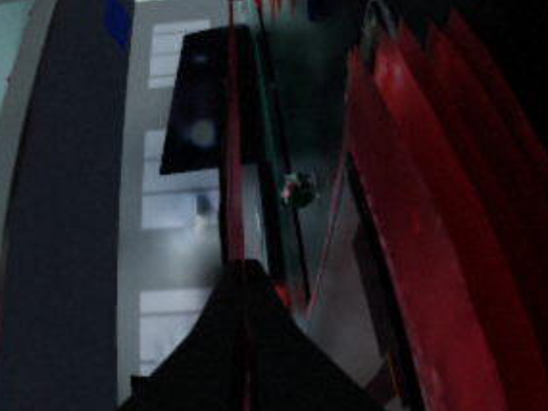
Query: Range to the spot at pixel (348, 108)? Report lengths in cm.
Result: 20.7
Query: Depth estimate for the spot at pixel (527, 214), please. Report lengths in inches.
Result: 6.2
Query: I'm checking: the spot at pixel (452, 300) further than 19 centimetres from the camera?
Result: Nope.
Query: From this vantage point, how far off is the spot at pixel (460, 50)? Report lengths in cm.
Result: 20.5
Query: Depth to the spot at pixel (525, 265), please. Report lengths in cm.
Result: 13.4
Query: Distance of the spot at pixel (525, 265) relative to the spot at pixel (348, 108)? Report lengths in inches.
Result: 4.3
